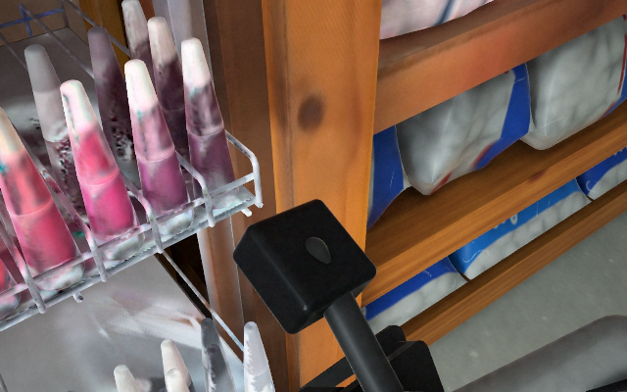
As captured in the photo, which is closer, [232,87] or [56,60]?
[232,87]

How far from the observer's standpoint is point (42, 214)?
0.822 feet

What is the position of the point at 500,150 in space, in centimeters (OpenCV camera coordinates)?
(20.6, -5.0, 66.8)

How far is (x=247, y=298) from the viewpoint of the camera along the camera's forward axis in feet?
1.645

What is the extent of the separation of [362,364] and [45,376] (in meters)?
0.351

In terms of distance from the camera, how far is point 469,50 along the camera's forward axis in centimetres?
47.8

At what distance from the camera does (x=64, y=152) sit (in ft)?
0.957

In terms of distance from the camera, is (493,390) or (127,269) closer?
(493,390)

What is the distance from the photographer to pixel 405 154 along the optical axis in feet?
1.998

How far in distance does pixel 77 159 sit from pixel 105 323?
0.992 ft

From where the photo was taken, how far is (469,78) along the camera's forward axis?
0.499 m

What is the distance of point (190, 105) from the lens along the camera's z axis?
27.8cm

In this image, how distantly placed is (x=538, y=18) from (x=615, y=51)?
0.216 metres

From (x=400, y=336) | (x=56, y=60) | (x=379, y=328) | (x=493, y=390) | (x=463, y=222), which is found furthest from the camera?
(x=379, y=328)

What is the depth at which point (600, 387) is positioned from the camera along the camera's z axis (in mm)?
181

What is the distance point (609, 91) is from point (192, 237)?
22.08 inches

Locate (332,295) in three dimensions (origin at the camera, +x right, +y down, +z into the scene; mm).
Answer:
(7, 37, 225)

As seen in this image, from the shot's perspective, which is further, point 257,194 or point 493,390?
point 257,194

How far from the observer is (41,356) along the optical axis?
494 millimetres

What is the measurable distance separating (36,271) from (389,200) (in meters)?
0.379

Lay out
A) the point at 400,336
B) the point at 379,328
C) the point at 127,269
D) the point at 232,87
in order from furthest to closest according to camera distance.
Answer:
the point at 379,328, the point at 127,269, the point at 232,87, the point at 400,336

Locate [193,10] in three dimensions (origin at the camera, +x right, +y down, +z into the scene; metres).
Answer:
(-0.065, -0.101, 0.328)

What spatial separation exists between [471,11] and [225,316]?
1.058 ft
